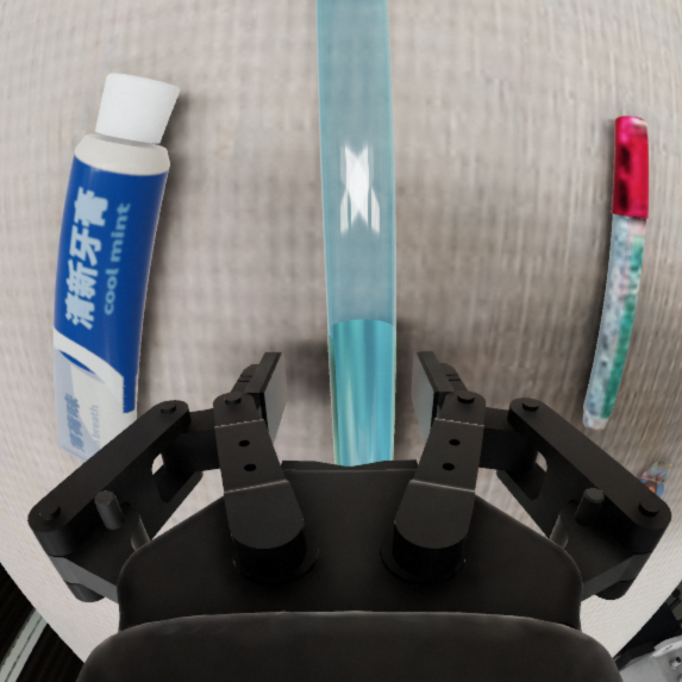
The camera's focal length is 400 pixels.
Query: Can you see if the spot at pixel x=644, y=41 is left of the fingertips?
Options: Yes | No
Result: No
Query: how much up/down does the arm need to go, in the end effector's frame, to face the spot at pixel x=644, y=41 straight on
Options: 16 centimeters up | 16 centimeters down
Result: 16 centimeters up
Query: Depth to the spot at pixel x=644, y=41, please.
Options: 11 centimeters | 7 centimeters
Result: 11 centimeters
